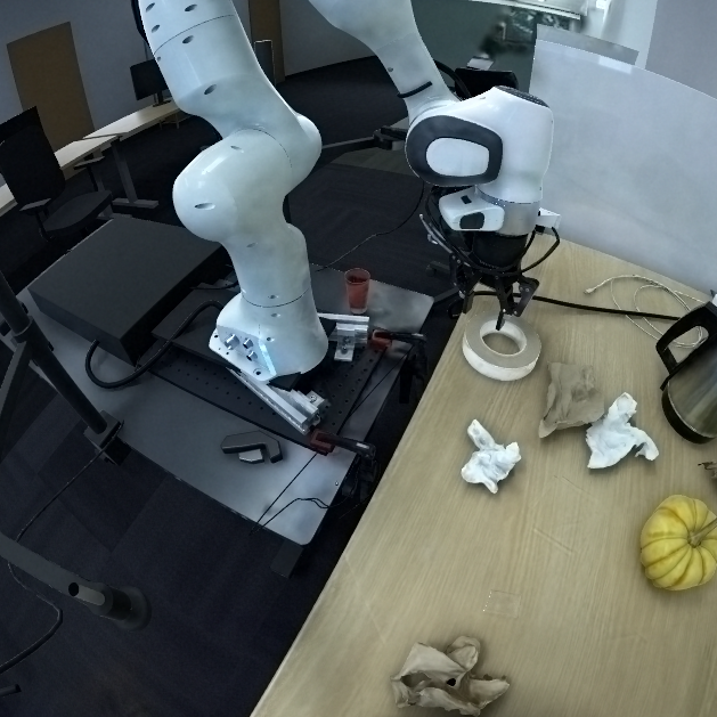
Give me the difference in range between the brown paper located at (x=565, y=404) and point (x=457, y=529), the first being farther. Measure in mm. 95mm
Seen from the camera, which is farther off, the white crumpled tissue located at (x=497, y=459) or point (x=75, y=520)? point (x=75, y=520)
The yellow pumpkin located at (x=683, y=561) vs point (x=703, y=472), which is nearer the lens? the yellow pumpkin located at (x=683, y=561)
what depth is point (x=422, y=474) at
Measure in mm. 499mm
What's the range from the camera to point (x=446, y=275)? Measure in mm. 2117mm
How distant is the white crumpled tissue located at (x=497, y=459) from the brown paper located at (x=565, y=404)? Measure in mm. 170mm
